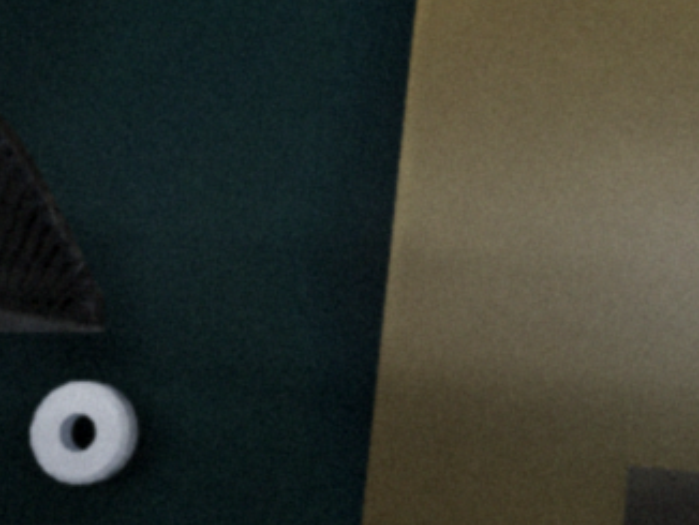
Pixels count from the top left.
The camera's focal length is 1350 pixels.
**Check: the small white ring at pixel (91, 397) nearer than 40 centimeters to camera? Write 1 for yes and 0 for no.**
1

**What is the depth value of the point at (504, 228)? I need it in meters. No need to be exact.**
That's 0.21 meters.

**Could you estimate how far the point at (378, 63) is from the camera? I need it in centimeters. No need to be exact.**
About 22 centimeters.

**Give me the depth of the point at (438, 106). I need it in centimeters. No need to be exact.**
Looks like 22 centimeters.

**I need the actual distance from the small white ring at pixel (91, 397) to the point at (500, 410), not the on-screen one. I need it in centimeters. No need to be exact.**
Around 6 centimeters, point to point.

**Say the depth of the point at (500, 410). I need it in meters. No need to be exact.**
The camera is 0.21 meters from the point at (500, 410).

